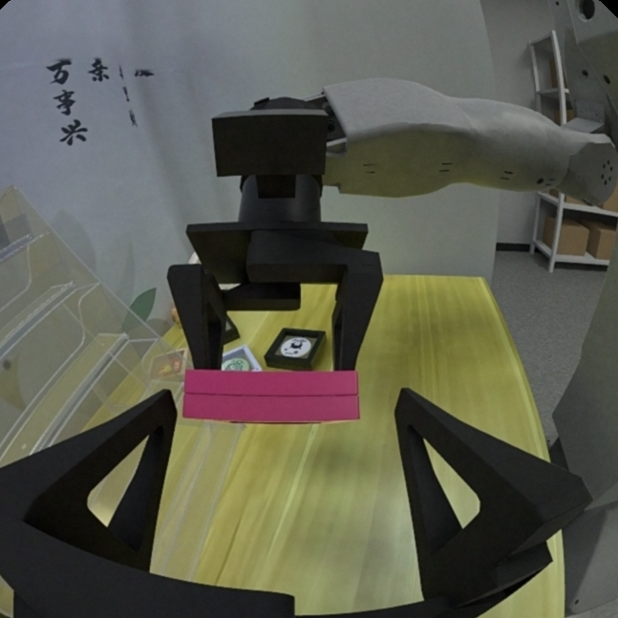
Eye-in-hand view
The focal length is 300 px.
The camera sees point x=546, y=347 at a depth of 126.3 centimeters.
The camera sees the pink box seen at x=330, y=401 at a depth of 10.7 centimeters.
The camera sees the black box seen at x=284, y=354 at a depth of 40.3 centimeters.
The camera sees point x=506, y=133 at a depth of 20.5 centimeters.
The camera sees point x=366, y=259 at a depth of 15.4 centimeters.
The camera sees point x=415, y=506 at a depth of 8.3 centimeters.
